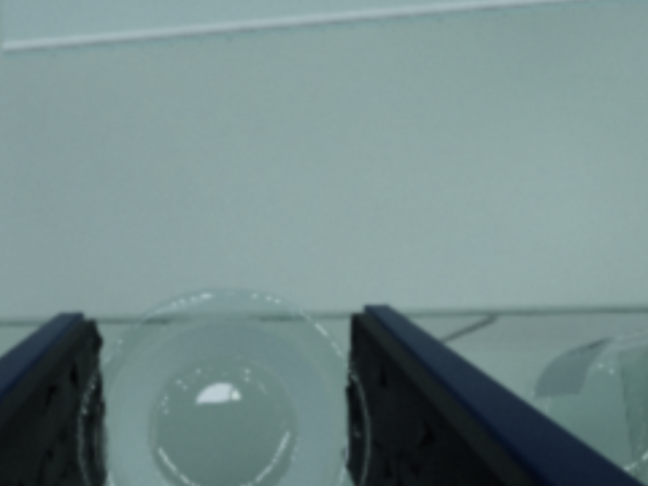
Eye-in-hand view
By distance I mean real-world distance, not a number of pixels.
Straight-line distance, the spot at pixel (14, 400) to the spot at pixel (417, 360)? 1.6 inches
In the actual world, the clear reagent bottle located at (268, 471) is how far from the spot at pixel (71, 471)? 3.4 inches
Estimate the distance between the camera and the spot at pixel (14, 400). 2.0 inches
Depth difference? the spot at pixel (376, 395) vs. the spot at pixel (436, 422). 0.8 inches
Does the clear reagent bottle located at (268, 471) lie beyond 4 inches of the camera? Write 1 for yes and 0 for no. 1
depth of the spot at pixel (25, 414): 1.9 inches
